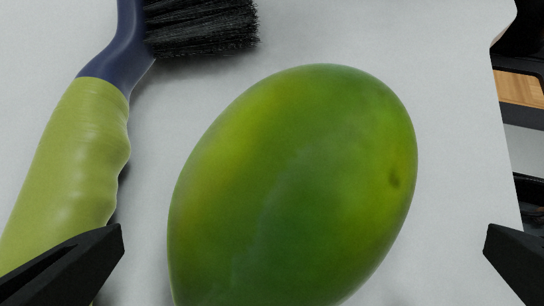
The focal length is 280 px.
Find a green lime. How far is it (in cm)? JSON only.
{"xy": [282, 217], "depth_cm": 5.4}
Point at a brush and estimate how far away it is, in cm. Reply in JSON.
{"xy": [79, 180], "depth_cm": 9.2}
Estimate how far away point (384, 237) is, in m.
0.062
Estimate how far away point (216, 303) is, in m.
0.058
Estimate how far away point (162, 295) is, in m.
0.096
